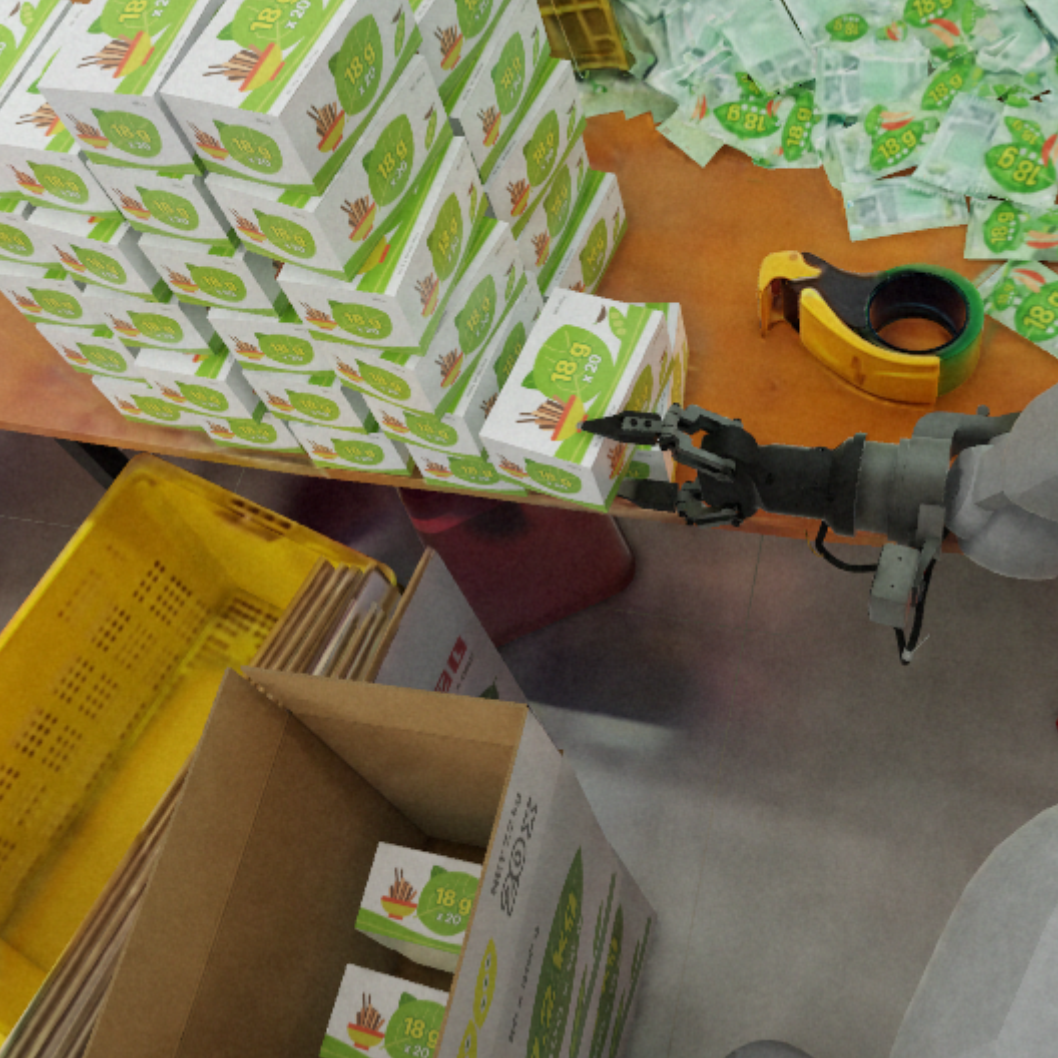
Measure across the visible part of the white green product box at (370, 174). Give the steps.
Actual size ~ 16.4 cm
Edges: (245, 248), (450, 128)
Size in pixels = sqrt((450 - 245)**2 + (248 - 128)**2) = 238 px
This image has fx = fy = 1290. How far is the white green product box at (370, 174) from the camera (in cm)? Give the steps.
Depth = focal length * actual size / size in pixels = 1290 * 16.4 / 238 = 88.9 cm
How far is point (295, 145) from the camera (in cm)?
76.2
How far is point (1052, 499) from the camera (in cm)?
72.6
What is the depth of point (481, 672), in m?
1.393
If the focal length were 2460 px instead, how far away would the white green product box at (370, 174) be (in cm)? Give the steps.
Depth = focal length * actual size / size in pixels = 2460 * 16.4 / 238 = 169.5 cm
